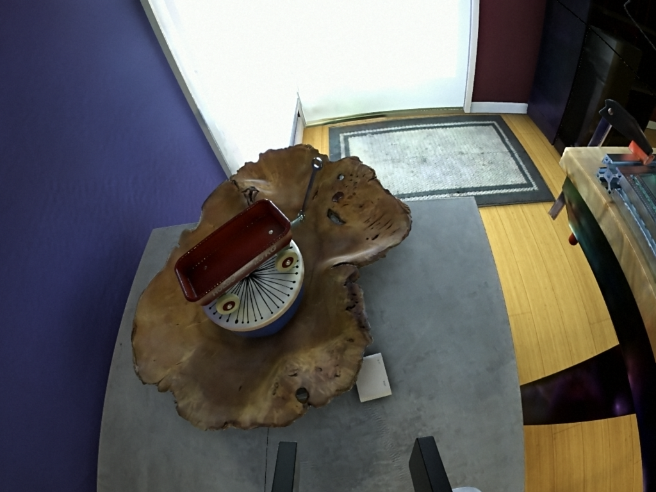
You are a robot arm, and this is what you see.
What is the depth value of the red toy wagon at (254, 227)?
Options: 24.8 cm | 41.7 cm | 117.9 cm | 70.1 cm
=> 24.8 cm
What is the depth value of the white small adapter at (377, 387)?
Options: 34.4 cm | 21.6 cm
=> 21.6 cm
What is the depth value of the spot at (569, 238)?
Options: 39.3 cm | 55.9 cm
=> 39.3 cm
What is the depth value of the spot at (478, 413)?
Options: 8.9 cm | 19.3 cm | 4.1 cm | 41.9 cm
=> 19.3 cm
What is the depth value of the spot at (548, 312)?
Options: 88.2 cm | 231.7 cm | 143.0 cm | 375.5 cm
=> 88.2 cm
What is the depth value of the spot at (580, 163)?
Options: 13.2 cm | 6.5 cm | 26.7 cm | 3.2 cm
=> 26.7 cm
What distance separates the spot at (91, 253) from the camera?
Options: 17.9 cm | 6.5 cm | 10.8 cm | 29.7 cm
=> 29.7 cm
